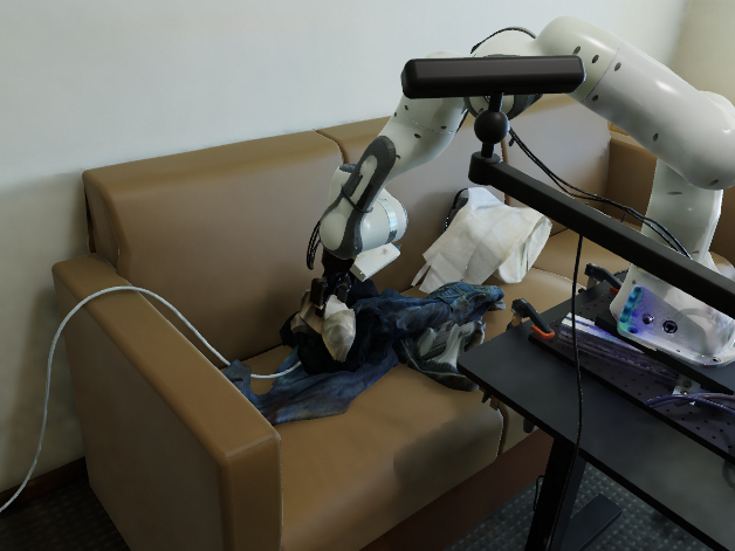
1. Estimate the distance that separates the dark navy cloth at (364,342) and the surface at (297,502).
~0.4 meters
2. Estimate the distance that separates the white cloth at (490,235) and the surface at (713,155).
~0.9 meters
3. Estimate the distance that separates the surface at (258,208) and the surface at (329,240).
~0.4 meters
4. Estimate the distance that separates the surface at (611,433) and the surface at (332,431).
~0.6 meters
